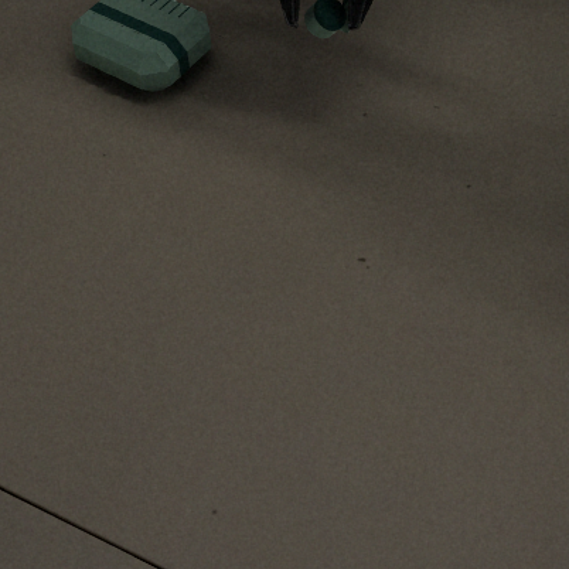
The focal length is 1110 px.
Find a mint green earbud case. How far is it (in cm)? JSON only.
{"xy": [164, 46], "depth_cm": 46.3}
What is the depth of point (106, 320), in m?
0.402
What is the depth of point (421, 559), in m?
0.344
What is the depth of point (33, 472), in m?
0.365
